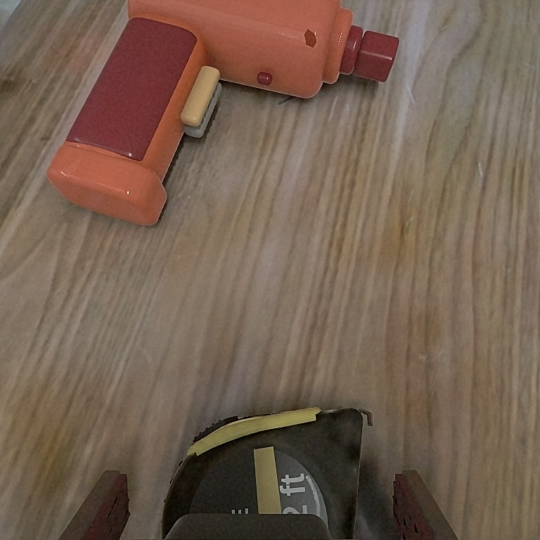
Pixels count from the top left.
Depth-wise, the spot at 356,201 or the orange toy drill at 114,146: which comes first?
The orange toy drill at 114,146 is nearer the lens.
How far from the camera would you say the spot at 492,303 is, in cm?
I'd say 18.9 cm.
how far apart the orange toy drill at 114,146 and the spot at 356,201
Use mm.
Close to 117 mm.
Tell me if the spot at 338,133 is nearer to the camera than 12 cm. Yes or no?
No
